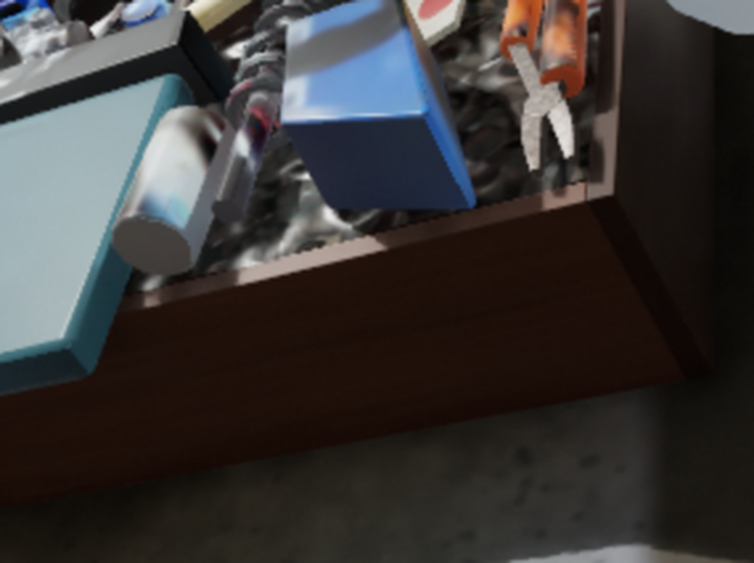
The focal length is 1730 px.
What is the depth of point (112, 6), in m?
1.28
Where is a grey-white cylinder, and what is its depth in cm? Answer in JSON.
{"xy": [160, 228], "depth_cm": 90.3}
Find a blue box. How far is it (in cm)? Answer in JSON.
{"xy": [358, 146], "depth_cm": 85.1}
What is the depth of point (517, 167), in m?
0.85
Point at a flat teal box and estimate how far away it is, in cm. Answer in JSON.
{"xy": [6, 207], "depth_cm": 102.2}
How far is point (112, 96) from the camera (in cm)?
106.1
